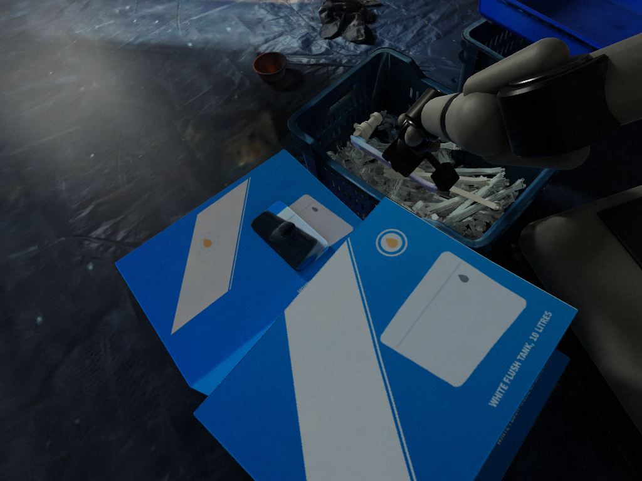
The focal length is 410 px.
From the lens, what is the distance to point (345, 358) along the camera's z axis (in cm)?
62.0

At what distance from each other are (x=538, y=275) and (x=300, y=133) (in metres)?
0.566

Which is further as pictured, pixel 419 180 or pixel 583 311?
pixel 419 180

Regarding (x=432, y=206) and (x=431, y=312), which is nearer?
(x=431, y=312)

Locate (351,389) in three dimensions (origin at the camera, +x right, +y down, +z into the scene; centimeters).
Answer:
(4.4, 21.5, 59.7)

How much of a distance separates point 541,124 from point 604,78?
5.5 cm

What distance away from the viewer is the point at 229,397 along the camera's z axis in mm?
612

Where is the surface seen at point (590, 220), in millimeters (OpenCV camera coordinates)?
(516, -38, 791)

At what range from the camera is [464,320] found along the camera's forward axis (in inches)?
24.93

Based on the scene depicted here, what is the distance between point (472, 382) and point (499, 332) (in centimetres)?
9.0

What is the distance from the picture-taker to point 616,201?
808 mm

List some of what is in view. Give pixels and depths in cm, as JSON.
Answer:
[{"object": "off-white plastic strip", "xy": [469, 195], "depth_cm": 90.6}, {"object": "rounded rectangular slab", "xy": [289, 232], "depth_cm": 87.2}, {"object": "blue carton", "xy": [409, 341], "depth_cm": 62.4}, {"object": "translucent white rod", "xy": [360, 143], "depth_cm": 93.3}, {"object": "black cloth", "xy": [353, 27], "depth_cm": 144.8}, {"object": "reddish-brown bowl", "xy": [269, 69], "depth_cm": 141.8}]

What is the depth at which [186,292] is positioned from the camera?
2.844 feet

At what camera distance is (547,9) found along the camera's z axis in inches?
41.23

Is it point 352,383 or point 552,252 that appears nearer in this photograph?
point 352,383

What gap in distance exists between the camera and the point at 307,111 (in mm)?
934

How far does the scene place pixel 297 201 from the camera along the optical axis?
37.51 inches

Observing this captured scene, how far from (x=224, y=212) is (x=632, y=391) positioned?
83.7 cm
